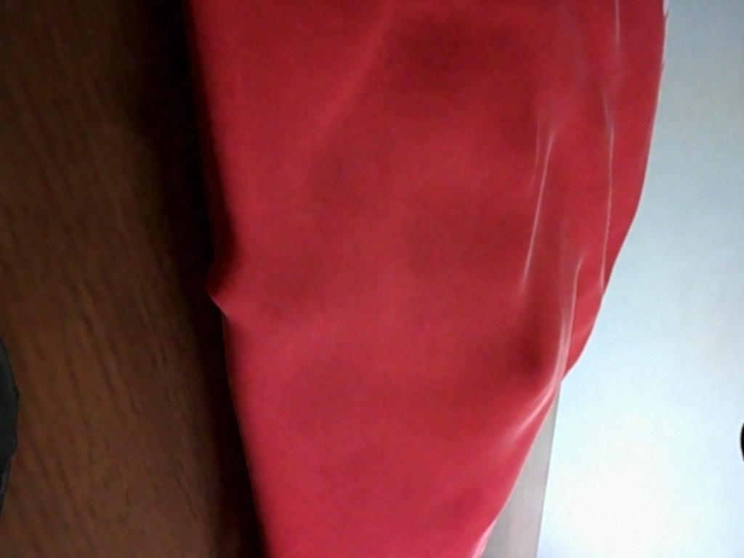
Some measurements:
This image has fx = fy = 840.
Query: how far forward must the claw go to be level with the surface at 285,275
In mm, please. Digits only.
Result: 20
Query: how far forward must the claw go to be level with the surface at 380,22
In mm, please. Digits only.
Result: 35
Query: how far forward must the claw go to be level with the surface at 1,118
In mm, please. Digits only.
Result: 13
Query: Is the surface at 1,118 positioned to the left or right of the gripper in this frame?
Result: left
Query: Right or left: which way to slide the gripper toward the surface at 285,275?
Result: left
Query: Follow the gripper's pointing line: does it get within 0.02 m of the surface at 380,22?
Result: no
